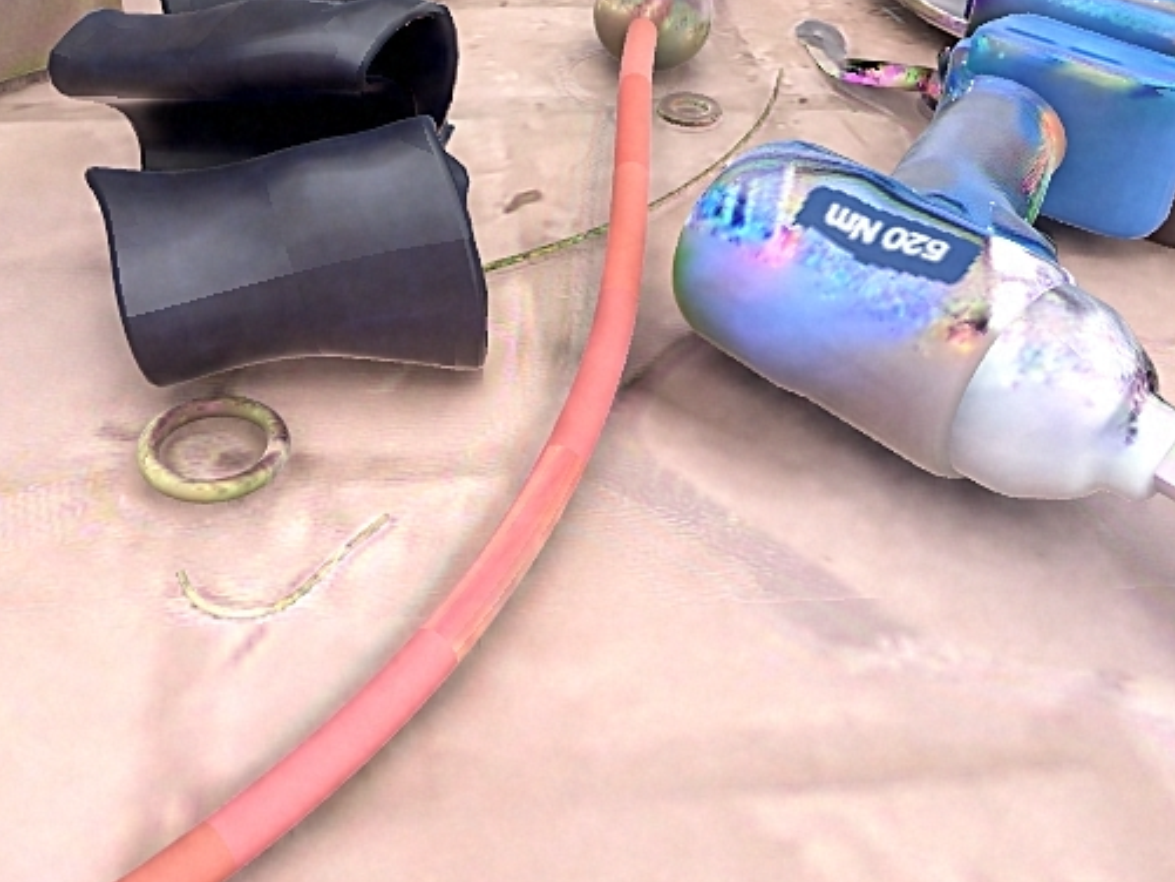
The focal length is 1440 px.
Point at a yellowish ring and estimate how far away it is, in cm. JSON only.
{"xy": [162, 475], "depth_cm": 36.2}
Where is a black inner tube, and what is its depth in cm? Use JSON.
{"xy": [249, 214], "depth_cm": 37.4}
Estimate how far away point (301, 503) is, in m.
0.365
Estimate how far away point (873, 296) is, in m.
0.354
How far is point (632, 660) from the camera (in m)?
0.326
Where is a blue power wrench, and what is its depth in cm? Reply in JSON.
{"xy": [845, 308], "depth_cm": 35.8}
